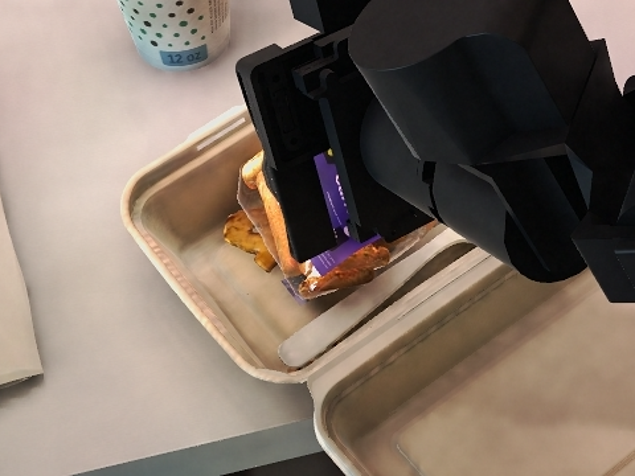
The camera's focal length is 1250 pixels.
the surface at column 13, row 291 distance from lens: 681 mm.
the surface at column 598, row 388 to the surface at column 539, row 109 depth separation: 208 mm.
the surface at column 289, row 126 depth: 530 mm.
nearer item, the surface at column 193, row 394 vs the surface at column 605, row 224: The surface at column 605, row 224.
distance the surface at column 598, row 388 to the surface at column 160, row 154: 290 mm.
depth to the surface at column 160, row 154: 740 mm.
